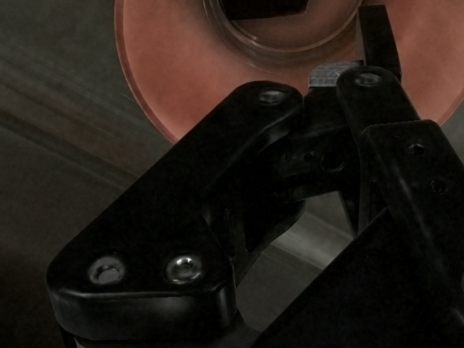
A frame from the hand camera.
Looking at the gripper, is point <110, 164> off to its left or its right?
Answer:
left
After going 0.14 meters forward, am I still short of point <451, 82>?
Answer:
no
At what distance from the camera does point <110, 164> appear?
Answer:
about 0.340 meters
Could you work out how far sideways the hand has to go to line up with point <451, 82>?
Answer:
right: 0.027 meters
